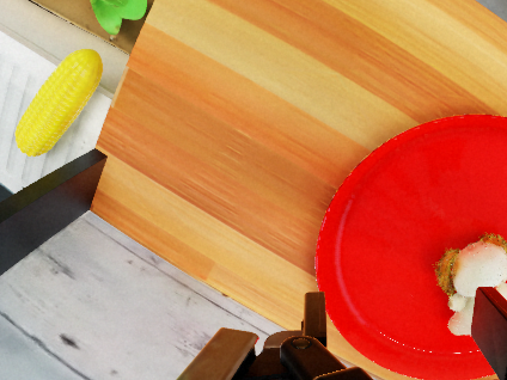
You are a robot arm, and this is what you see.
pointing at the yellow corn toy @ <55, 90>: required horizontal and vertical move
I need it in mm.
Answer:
191 mm left, then 93 mm up
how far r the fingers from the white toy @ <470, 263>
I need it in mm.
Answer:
80 mm
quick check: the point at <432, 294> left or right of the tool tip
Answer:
right
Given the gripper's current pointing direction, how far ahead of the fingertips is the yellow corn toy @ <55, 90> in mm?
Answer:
83 mm
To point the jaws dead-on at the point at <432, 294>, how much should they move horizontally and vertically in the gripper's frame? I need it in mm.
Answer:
43 mm right, then 40 mm down
